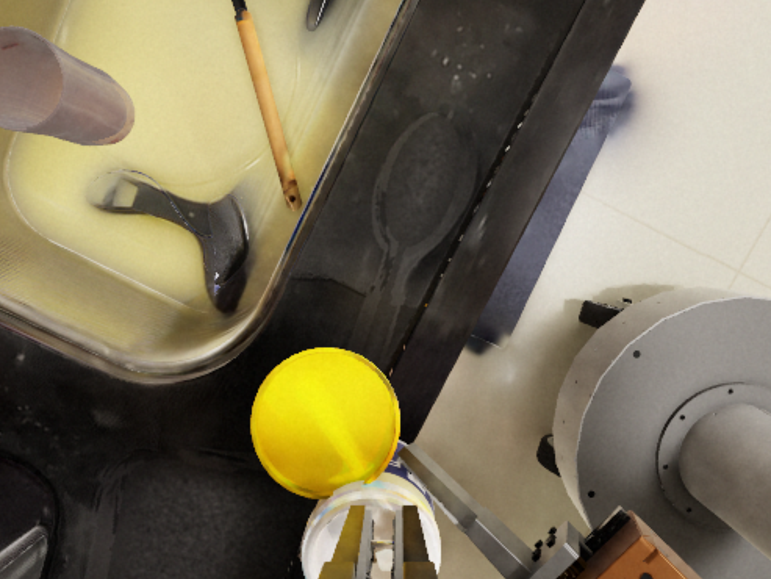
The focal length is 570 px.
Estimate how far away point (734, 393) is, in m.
0.928
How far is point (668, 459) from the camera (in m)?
0.943
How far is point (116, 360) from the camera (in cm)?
41.5
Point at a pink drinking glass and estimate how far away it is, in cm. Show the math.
Location: (16, 64)
Edges: (26, 132), (70, 54)
Apparent size = sqrt((70 - 26)**2 + (132 - 54)**2) = 90 px
True size ~ 6.7 cm
Distance = focal length * true size / apparent size = 570 * 6.7 / 90 = 42.4 cm
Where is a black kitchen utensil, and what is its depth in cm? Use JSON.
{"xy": [149, 193], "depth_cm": 52.6}
